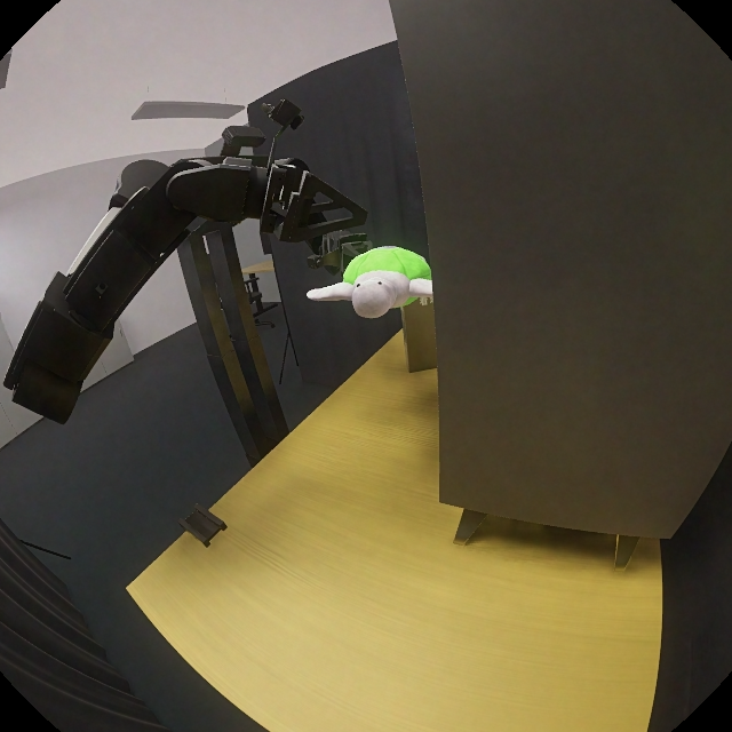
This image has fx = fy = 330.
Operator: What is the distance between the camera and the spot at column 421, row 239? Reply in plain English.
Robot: Maybe 1.559m.
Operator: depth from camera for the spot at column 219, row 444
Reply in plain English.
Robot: Roughly 1.982m.
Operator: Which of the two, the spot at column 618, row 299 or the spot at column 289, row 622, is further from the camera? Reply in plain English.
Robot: The spot at column 289, row 622 is more distant.
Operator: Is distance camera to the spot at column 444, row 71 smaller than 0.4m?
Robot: Yes.
